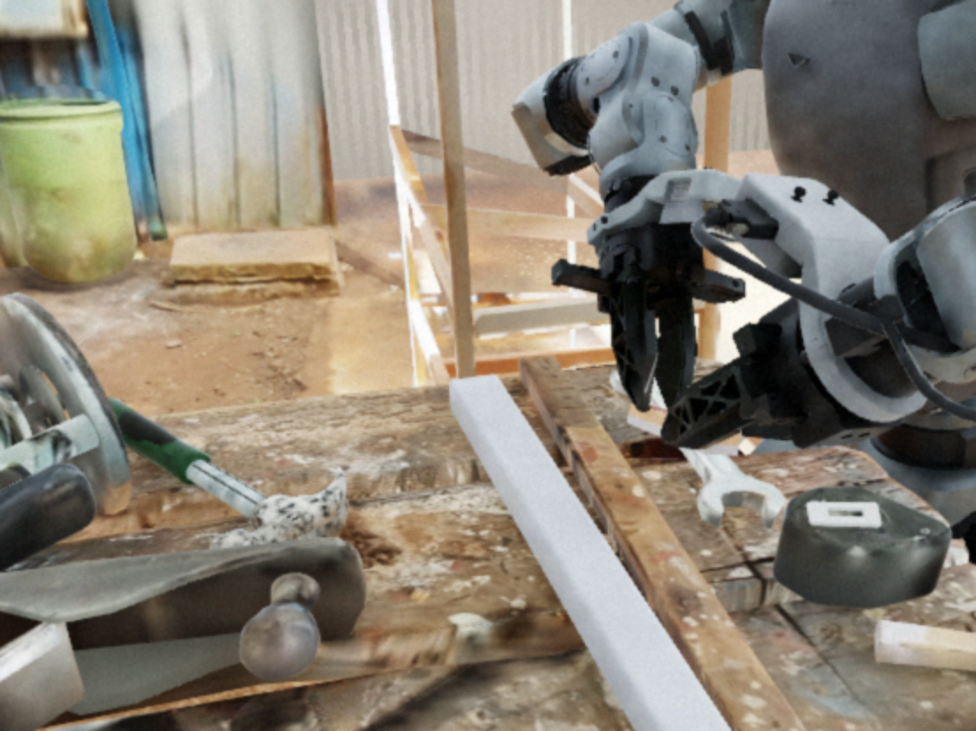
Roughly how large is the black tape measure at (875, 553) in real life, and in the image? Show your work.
Real size ≈ 8.5 cm
Endpoints: (780, 533), (942, 568)
Apparent size = √((942 − 780)² + (568 − 533)²) = 166 px
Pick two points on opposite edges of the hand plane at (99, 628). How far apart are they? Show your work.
Real size ≈ 7.1 cm
Endpoints: (90, 560), (110, 709)
Apparent size = √((110 − 90)² + (709 − 560)²) = 150 px
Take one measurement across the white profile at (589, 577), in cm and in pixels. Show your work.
Real size ≈ 3.9 cm
Endpoints: (558, 598), (618, 559)
Apparent size = √((618 − 558)² + (598 − 559)²) = 72 px
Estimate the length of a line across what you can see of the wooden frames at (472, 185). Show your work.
Real size ≈ 44.4 cm
Endpoints: (396, 193), (577, 176)
Apparent size = √((577 − 396)² + (193 − 176)²) = 182 px
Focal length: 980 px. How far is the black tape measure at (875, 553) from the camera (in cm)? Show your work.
Distance = focal length × real size ÷ apparent size = 980 × 8.5 ÷ 166 = 50.2 cm
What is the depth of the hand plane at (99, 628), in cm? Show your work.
Distance = focal length × real size ÷ apparent size = 980 × 7.1 ÷ 150 = 46.4 cm
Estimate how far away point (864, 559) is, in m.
0.51
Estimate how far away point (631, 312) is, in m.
0.54
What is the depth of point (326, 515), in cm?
59.4
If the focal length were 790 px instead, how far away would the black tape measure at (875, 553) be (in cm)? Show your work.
Distance = focal length × real size ÷ apparent size = 790 × 8.5 ÷ 166 = 40.5 cm
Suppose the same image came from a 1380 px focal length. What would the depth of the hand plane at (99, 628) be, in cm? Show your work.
Distance = focal length × real size ÷ apparent size = 1380 × 7.1 ÷ 150 = 65.3 cm
